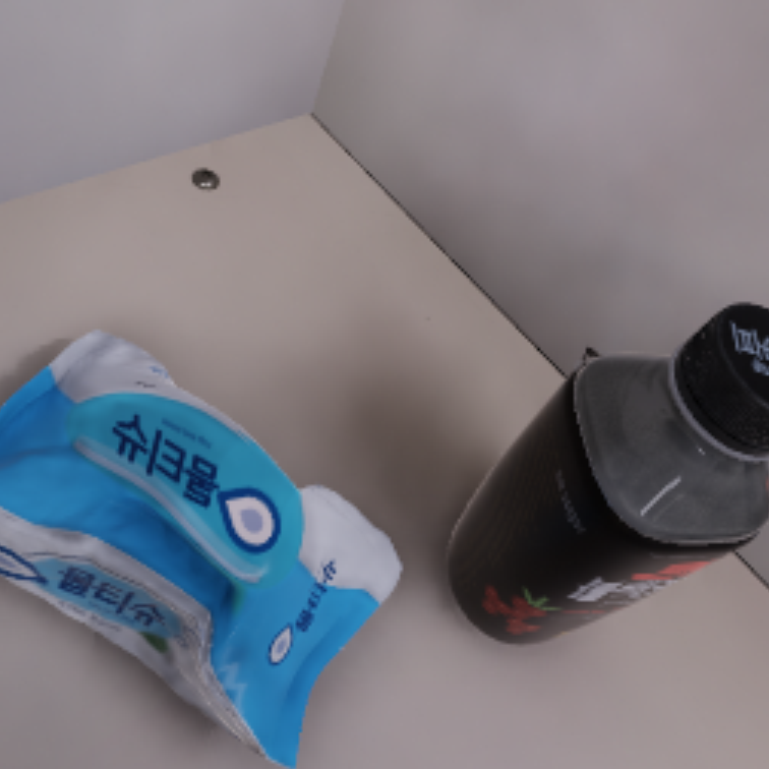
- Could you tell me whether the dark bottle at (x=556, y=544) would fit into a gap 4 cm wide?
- no
